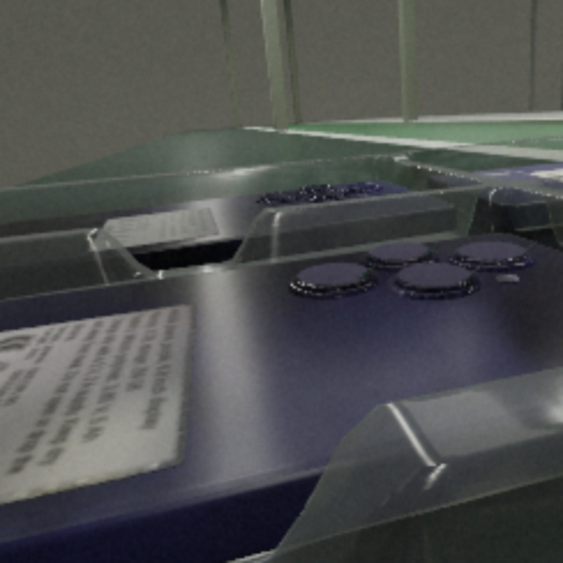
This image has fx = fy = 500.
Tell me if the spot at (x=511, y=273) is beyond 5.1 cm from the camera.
Yes
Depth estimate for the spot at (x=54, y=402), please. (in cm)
About 7.2 cm
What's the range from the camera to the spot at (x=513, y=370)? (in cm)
About 6.4 cm
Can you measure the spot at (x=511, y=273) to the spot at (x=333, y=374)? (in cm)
About 5.2 cm
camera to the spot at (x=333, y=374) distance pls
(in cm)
About 6.9 cm
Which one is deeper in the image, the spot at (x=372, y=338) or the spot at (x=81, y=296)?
The spot at (x=81, y=296)
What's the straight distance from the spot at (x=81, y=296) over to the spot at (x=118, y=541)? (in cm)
About 7.4 cm
